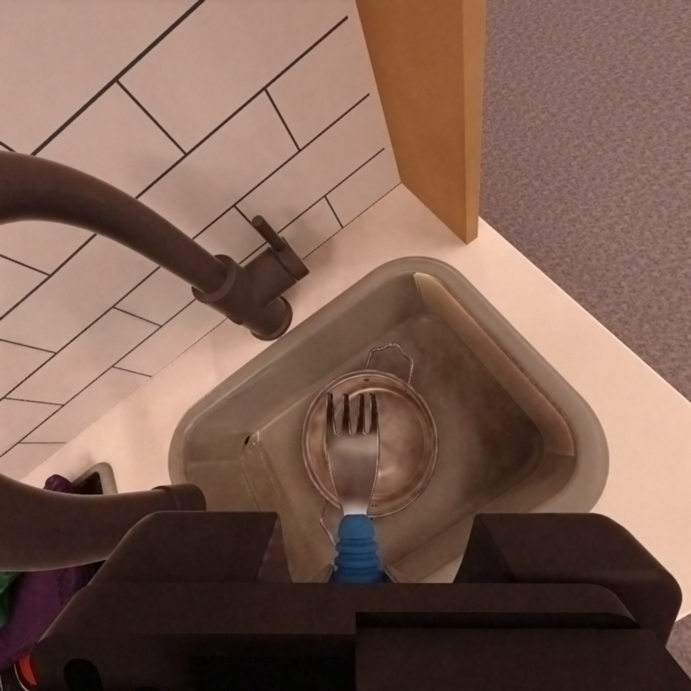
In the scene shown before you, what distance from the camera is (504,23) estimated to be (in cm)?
109.6

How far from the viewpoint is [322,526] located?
0.237 m

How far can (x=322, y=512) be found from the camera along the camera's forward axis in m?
0.241

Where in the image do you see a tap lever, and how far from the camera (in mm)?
(266, 231), 189 mm

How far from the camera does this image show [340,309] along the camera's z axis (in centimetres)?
23.5

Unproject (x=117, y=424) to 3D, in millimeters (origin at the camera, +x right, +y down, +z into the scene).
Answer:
(-187, 65, 279)

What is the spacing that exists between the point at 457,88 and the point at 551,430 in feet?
0.600

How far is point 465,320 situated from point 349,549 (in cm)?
15.0

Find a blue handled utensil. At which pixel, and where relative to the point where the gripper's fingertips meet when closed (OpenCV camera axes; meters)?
(353, 494), offset (-0.001, -0.029, 0.009)

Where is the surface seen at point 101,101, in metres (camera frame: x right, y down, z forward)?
(-0.098, -0.098, 0.137)

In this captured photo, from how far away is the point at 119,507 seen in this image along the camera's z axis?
11.7 cm

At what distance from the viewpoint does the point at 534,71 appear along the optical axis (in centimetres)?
100.4

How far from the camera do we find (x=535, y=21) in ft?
3.470

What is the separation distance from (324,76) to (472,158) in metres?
0.086

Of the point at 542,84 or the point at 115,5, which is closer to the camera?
the point at 115,5

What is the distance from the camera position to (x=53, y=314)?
0.196 metres

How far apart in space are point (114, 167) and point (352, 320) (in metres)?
0.158

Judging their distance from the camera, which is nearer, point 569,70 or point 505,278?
point 505,278
